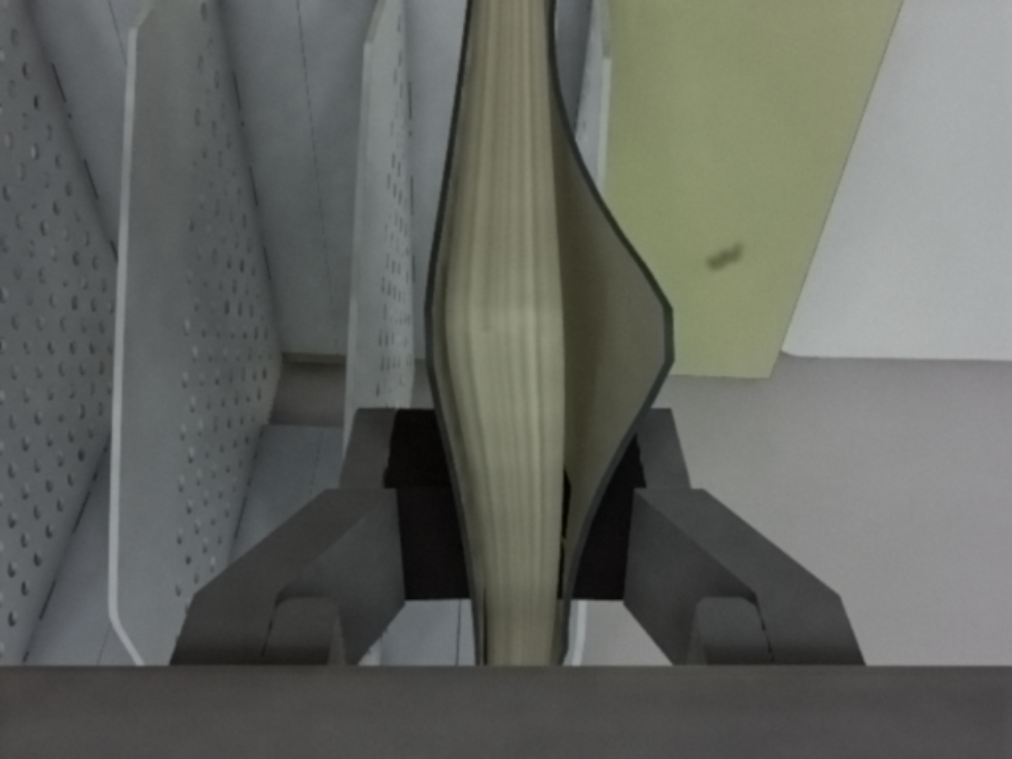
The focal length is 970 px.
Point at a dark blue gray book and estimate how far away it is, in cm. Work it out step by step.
Location: (539, 399)
Edges: (424, 332), (673, 332)
Size in pixels = 673 − 424 = 249 px
True size ≈ 2.2 cm
Depth = focal length × true size / size in pixels = 970 × 2.2 / 249 = 8.6 cm
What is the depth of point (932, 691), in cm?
7.2
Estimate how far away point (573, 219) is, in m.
0.101
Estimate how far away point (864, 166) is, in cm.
50.4
